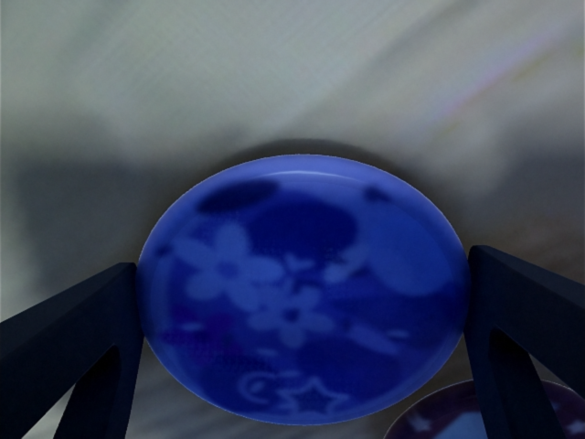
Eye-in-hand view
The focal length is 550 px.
What's the distance to the surface at (430, 332) from the camera position? Answer in cm. Tell me briefly. -> Roughly 10 cm from the viewpoint.
What's the camera's distance to the surface at (39, 364)? Answer in cm. Tell me briefly. -> The surface at (39, 364) sits about 6 cm away.
Which one is more in the foreground, the surface at (211, 387) or the surface at (311, 190)? Tell me briefly. -> Closer: the surface at (311, 190)
